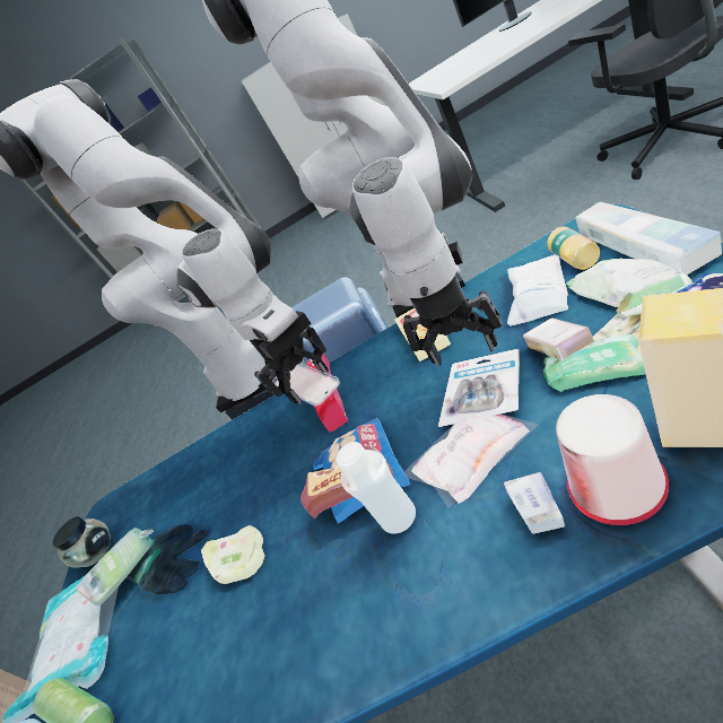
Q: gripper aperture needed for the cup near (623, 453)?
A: 101 millimeters.
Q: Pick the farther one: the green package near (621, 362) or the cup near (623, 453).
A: The green package.
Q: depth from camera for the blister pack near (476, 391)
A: 824 millimeters.
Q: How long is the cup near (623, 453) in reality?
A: 148 millimeters.
